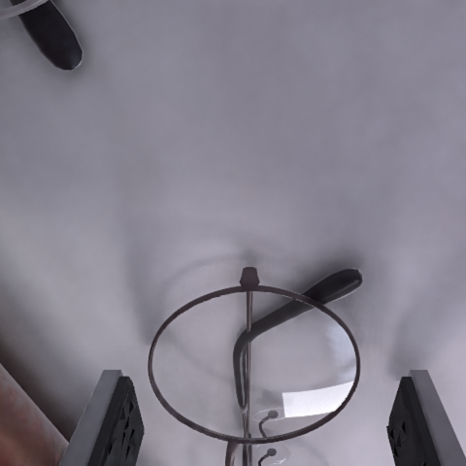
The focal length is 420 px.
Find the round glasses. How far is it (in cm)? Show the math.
Location: (230, 352)
Opposite edges: (147, 365), (361, 367)
Size in the image = √((361 - 147)² + (367 - 365)²) = 214 px
Physical size ≈ 5.3 cm
Distance = focal length · physical size / size in the image = 420 · 5.3 / 214 = 10.4 cm
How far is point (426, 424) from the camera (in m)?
0.09
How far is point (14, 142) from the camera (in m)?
0.09
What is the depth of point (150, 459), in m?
0.16
